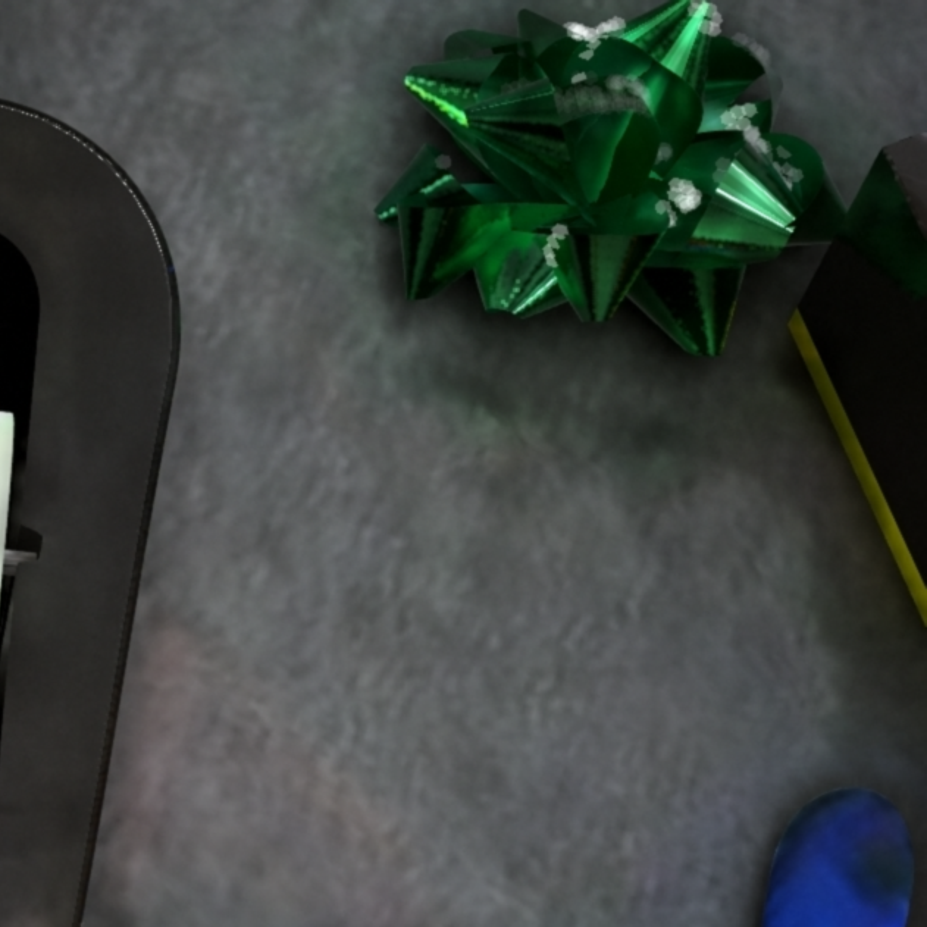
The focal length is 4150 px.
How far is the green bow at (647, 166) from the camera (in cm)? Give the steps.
Actual size ≈ 6.2 cm
Edge pixels: (446, 128), (846, 205)
Size in the image = √((846 − 446)² + (205 − 128)²) = 407 px
Depth = focal length × actual size ÷ size in the image = 4150 × 6.2 ÷ 407 = 63.2 cm
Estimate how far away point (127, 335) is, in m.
0.564
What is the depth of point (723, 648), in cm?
62.7
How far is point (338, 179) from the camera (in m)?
0.649
